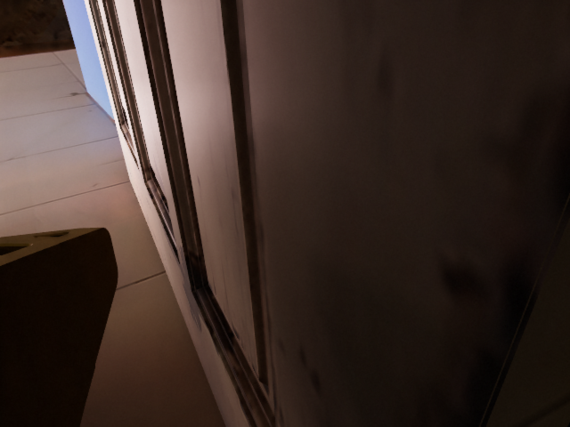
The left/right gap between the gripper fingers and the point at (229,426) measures 5.9 cm left.
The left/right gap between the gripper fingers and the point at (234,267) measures 3.7 cm left.
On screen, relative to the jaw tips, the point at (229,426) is lower.
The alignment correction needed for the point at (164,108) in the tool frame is 9.0 cm left and 2.3 cm down.
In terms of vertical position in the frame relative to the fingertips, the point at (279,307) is further down.
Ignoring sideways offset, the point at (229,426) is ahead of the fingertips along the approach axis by 16.2 cm.
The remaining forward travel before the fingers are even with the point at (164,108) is 20.3 cm.
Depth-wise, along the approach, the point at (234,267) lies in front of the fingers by 10.6 cm.
